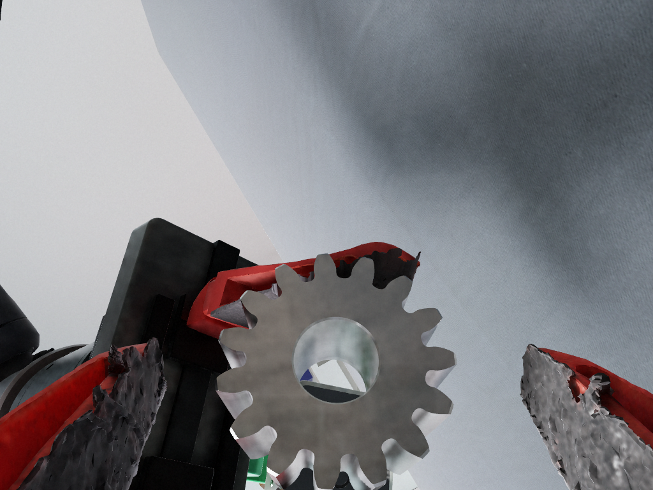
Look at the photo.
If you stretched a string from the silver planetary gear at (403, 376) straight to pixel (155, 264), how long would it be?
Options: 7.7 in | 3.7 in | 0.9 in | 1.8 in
3.7 in

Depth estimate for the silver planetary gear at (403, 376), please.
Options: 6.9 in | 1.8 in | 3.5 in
3.5 in

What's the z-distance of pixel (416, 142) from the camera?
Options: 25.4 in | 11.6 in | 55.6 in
11.6 in

